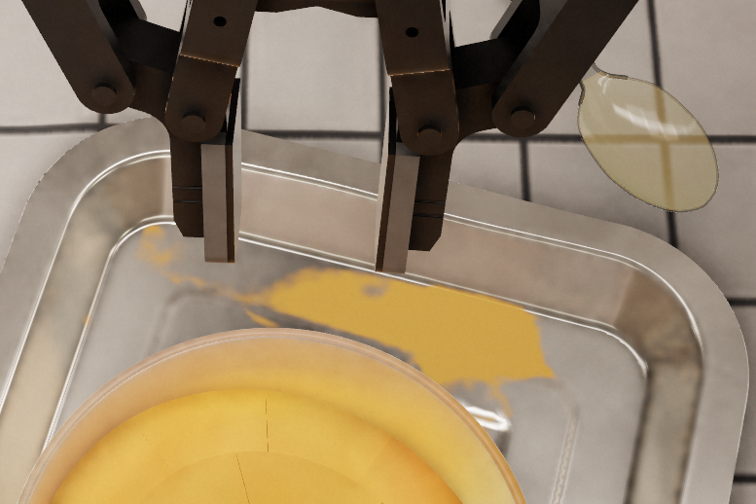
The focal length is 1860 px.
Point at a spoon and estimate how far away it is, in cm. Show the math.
Location: (649, 158)
Opposite edges: (581, 92), (715, 193)
Size in pixels = sqrt((715 - 581)^2 + (193 - 92)^2) = 168 px
Physical size: about 4.6 cm
Distance from the camera = focal length * physical size / size in pixels = 1860 * 4.6 / 168 = 50.9 cm
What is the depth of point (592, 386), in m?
0.473
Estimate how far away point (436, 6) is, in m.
0.349
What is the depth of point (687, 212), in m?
0.497
